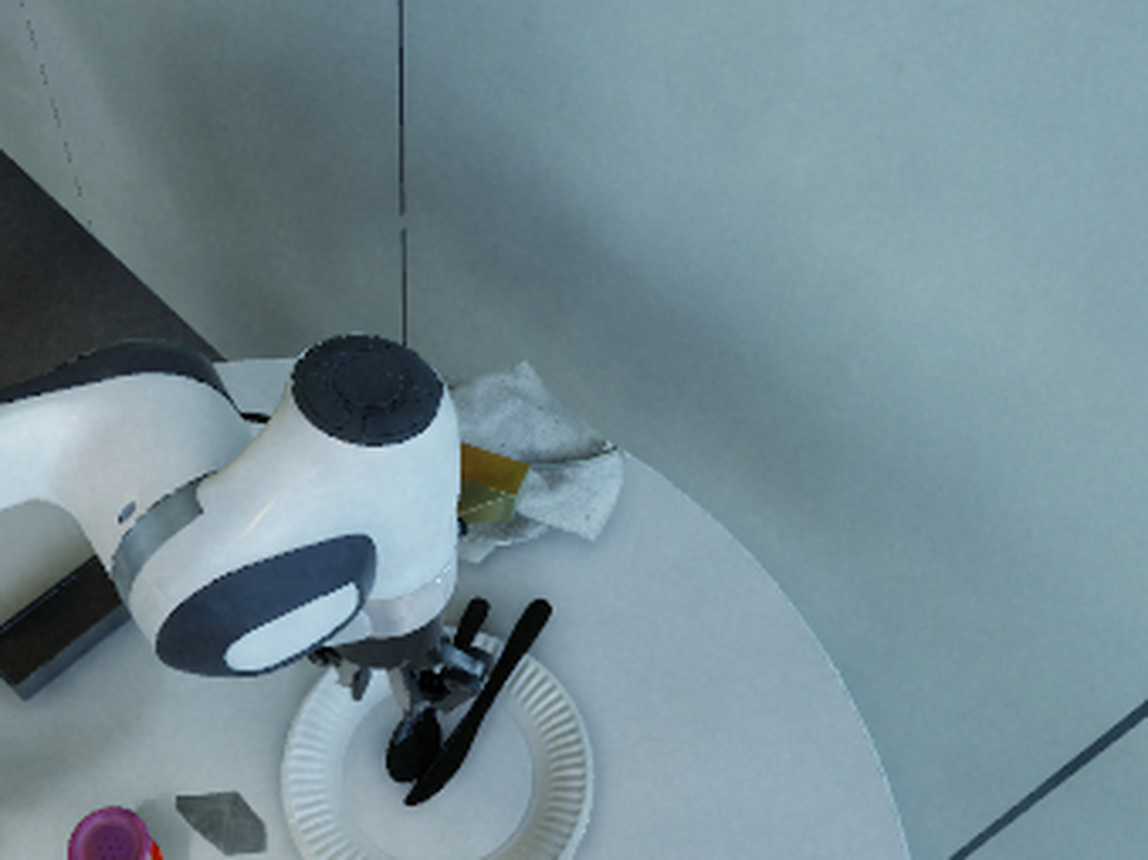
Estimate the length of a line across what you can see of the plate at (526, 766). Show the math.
True span ≈ 22.1 cm
Opposite edges: (285, 806), (592, 784)
Span in pixels = √((592 - 285)² + (806 - 784)²) = 308 px
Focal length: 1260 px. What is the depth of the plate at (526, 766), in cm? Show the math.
Depth = focal length · true span / span in pixels = 1260 · 22.1 / 308 = 90.4 cm
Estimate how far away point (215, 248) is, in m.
2.195
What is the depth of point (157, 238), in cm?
239.1
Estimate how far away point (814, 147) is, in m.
1.037
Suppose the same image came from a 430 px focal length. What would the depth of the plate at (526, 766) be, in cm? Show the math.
Depth = focal length · true span / span in pixels = 430 · 22.1 / 308 = 30.9 cm
